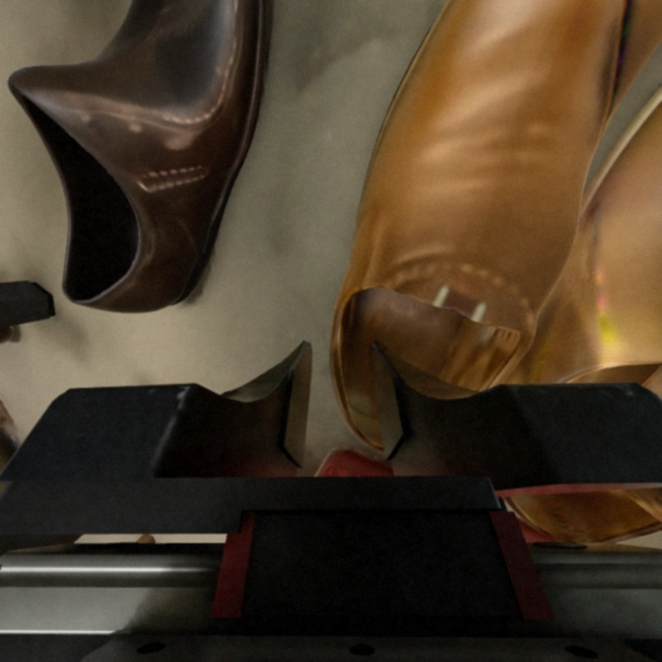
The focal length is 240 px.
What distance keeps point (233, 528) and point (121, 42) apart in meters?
0.240

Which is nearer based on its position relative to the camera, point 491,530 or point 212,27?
point 491,530

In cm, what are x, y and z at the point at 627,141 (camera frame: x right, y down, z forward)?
(13.0, -8.3, 10.4)

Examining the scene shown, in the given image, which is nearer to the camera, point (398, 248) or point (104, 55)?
point (398, 248)

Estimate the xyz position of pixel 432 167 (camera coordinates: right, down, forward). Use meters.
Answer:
(0.043, -0.069, 0.099)

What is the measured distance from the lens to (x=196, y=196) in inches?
6.53

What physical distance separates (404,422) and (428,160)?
0.348ft

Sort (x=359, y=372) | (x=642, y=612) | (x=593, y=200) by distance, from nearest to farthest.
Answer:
(x=642, y=612) → (x=593, y=200) → (x=359, y=372)

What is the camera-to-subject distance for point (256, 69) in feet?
0.467

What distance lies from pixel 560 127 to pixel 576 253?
0.063m

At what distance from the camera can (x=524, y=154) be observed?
8.1 centimetres

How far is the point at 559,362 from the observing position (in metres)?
0.102

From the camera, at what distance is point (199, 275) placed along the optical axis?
0.719 feet

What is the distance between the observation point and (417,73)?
0.333 feet

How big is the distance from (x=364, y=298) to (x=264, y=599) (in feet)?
0.476

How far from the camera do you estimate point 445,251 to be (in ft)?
0.274

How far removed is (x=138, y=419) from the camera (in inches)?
1.23
